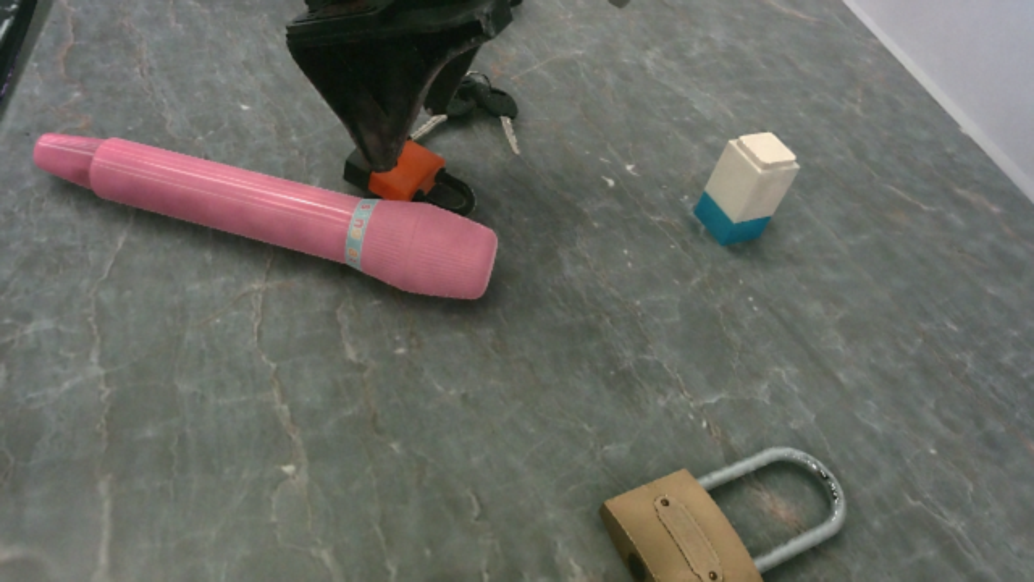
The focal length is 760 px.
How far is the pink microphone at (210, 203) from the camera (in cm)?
38.6
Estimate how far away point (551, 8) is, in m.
0.645
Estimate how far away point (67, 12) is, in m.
0.502
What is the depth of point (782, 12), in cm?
74.0
